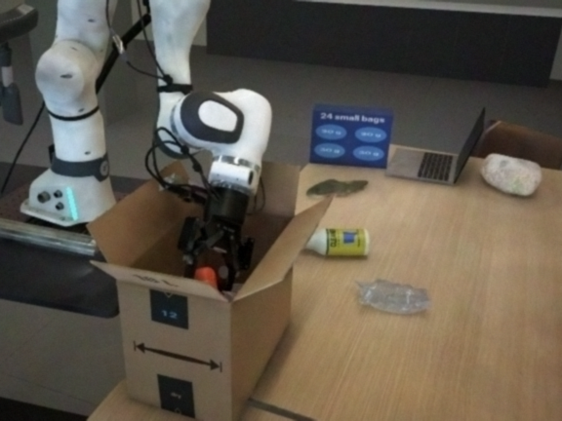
Where along the depth axis is point (63, 215), counting from the camera, in metres? Just the number.
1.30
Depth of point (330, 384) from the viewer, in metres? Just the number.
1.14
how far away is the blue package at pixel (343, 141) from the camera in this shot
Use metres. Just the number.
2.12
What depth does the camera see the laptop at pixel (429, 165) at, in metres? Just the number.
2.16
Which is closer to the camera if you compare point (412, 348) and point (554, 244)?
point (412, 348)
What's the distance to point (64, 88) from the camera position, in metres? Just the number.
1.11
